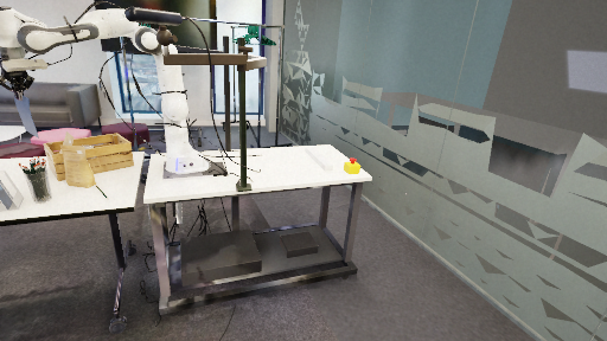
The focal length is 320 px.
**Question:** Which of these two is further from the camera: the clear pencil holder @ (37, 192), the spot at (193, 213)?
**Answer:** The spot at (193, 213).

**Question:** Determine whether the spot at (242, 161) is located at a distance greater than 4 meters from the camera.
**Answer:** No.

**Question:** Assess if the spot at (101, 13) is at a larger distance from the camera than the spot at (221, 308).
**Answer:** No.

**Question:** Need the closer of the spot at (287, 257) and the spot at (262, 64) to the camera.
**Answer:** The spot at (262, 64).

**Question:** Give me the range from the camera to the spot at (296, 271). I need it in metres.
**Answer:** 2.18 meters.

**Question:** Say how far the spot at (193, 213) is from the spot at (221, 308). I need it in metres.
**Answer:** 1.13 meters.

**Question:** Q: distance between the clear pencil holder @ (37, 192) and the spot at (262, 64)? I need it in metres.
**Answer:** 1.11 meters.

